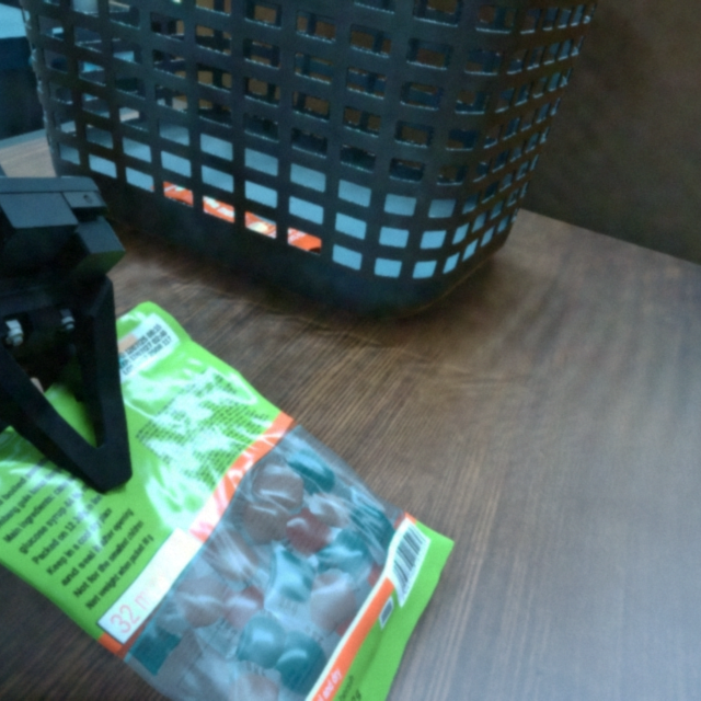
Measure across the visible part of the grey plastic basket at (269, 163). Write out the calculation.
Actual size ≈ 39.9 cm
Edge pixels: (51, 159), (537, 159)
Apparent size = 537 − 51 = 486 px
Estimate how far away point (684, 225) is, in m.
0.721
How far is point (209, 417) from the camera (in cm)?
30.7
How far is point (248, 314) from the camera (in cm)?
50.2
